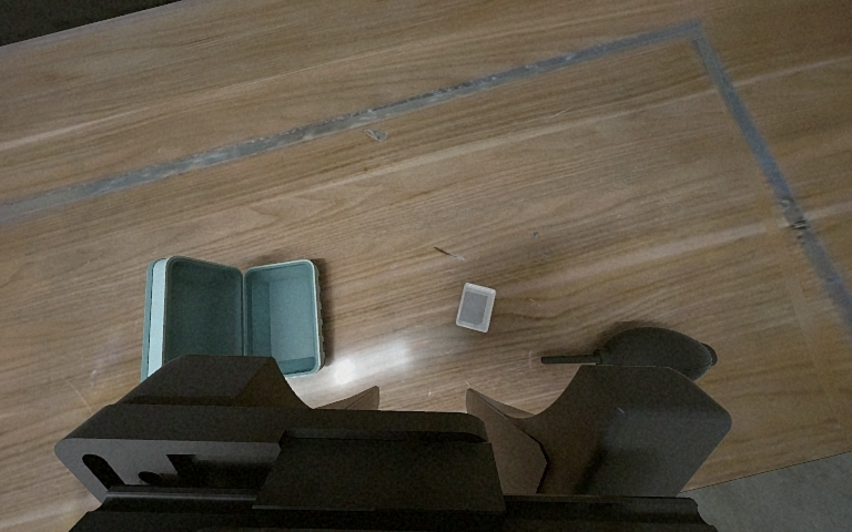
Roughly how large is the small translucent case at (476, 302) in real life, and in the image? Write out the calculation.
True span ≈ 4.6 cm
Edges: (471, 329), (481, 285)
Span in pixels = √((481 - 471)² + (329 - 285)²) = 45 px
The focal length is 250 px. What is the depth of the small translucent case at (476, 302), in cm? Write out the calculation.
Distance from the camera = focal length · true span / span in pixels = 250 · 4.6 / 45 = 25.6 cm
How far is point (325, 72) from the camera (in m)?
0.328
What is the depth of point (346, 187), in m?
0.299
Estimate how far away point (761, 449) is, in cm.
23.4
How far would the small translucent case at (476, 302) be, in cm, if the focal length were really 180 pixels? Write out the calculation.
Distance from the camera = focal length · true span / span in pixels = 180 · 4.6 / 45 = 18.4 cm
